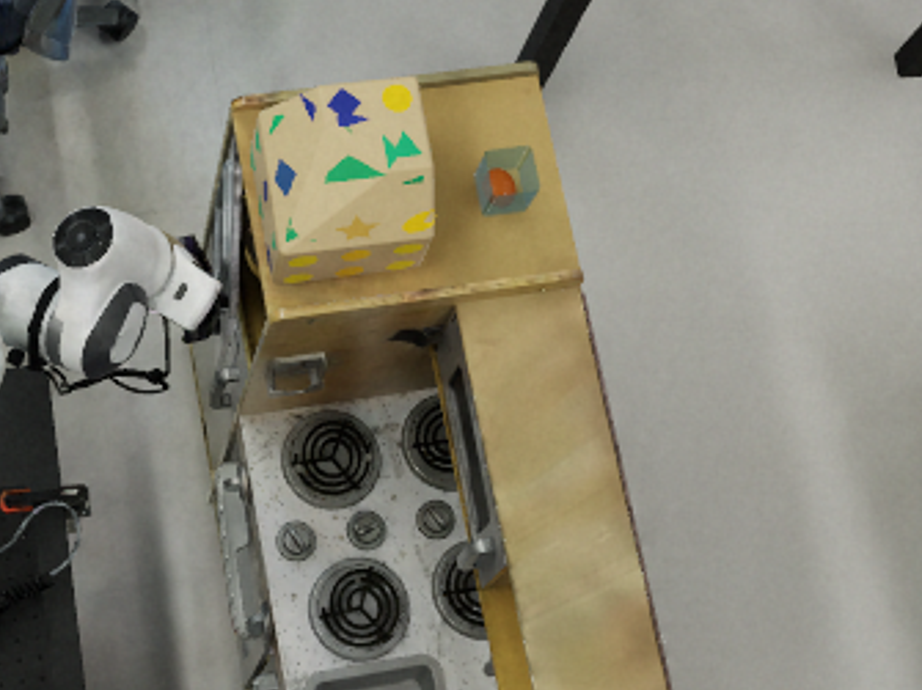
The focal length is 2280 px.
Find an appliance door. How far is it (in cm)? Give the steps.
Position in the image: (224, 268)
Endpoints: (223, 362), (228, 148)
Apparent size = sqrt((228 - 223)^2 + (362 - 148)^2) = 214 px
True size: about 26.6 cm
Depth = focal length * true size / apparent size = 2280 * 26.6 / 214 = 283.4 cm
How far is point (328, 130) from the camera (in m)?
2.561
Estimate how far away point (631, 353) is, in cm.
377.8
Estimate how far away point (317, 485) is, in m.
3.043
